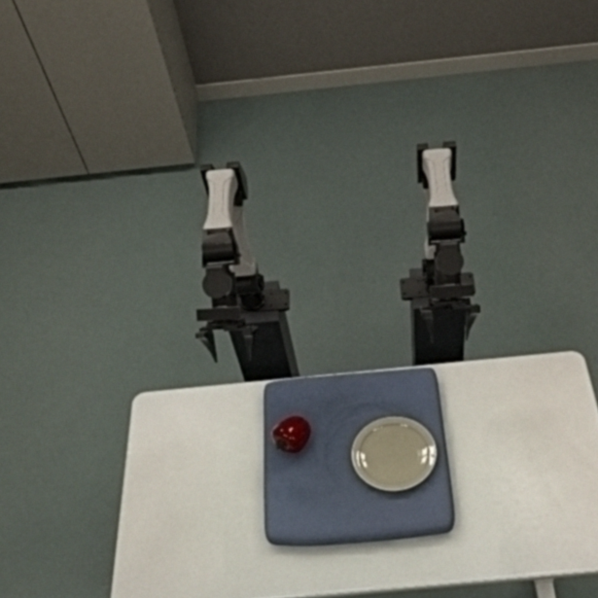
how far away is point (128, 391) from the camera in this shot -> 317 centimeters.
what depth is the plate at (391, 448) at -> 201 centimeters.
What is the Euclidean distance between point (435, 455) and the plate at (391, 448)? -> 10 centimeters.
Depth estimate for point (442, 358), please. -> 250 centimeters.
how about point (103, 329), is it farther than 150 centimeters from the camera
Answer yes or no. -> Yes.
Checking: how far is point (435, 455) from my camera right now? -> 197 centimeters.
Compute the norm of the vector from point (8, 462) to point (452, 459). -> 171 centimeters.
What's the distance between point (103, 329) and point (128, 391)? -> 32 centimeters.
